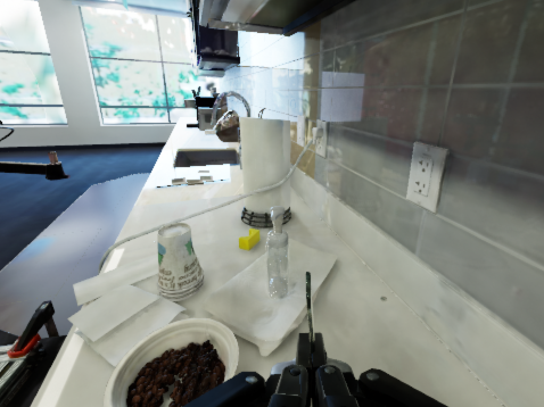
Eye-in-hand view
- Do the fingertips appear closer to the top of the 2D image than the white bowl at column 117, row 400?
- Yes.
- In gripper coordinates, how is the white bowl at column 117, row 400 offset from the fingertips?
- Relative to the jaws and in their own frame, the white bowl at column 117, row 400 is 8.9 in to the left, 5.6 in down and 6.6 in forward.
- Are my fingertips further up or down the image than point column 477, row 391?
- The fingertips are further up in the image.
